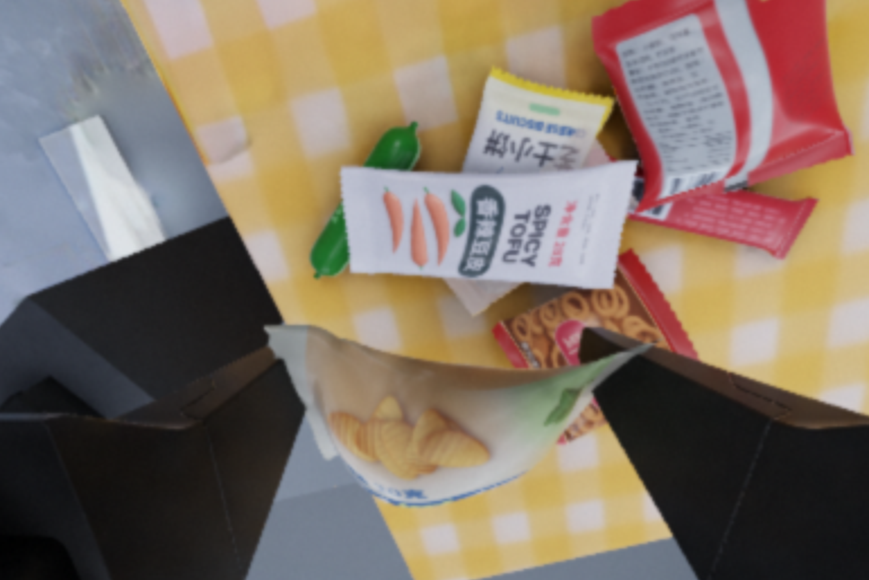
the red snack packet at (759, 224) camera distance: 8 inches.
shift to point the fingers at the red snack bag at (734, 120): 5 inches to the right / 2 inches up.
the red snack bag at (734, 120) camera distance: 6 inches.
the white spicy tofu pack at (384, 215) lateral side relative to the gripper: Left.
